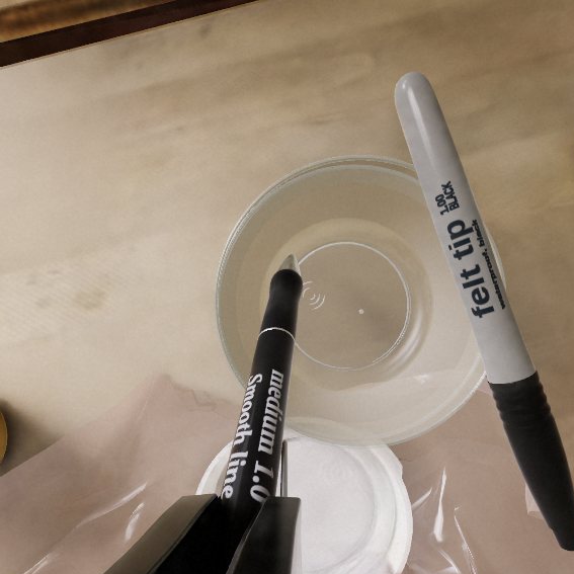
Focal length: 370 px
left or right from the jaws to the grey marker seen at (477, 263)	right
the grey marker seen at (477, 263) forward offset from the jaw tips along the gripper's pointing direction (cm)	2.3
